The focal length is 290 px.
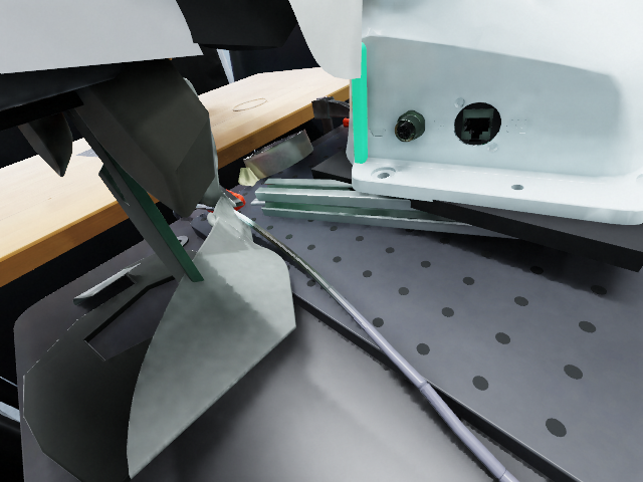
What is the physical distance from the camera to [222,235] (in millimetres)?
191

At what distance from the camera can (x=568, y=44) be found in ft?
0.40

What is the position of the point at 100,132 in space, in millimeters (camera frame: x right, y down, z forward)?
(-68, -34, 88)

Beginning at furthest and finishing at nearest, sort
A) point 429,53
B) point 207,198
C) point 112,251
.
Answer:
1. point 112,251
2. point 207,198
3. point 429,53

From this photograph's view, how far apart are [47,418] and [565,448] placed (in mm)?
240

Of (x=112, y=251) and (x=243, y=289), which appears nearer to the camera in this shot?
(x=243, y=289)

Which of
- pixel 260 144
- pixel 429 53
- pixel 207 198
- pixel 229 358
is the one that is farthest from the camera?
pixel 260 144

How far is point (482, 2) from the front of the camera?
0.435ft

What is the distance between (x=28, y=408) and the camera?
16.2cm

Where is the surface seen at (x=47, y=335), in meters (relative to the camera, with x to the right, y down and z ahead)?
(-0.205, 0.071, 0.213)

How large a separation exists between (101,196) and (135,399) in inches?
14.79

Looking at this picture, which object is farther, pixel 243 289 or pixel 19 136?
pixel 19 136

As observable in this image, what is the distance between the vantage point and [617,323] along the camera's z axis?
0.410 ft

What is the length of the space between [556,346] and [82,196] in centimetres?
52.3

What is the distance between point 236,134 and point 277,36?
0.44 metres

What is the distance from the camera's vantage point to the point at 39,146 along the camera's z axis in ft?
0.47

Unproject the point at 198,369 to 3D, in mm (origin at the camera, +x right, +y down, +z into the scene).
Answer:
(-51, 53, 117)

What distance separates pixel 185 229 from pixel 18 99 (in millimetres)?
246

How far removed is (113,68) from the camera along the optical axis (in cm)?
7.1

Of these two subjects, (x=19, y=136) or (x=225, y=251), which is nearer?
(x=225, y=251)

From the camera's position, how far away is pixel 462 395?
0.12 metres

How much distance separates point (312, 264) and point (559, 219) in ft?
0.45

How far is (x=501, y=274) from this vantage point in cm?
15.7
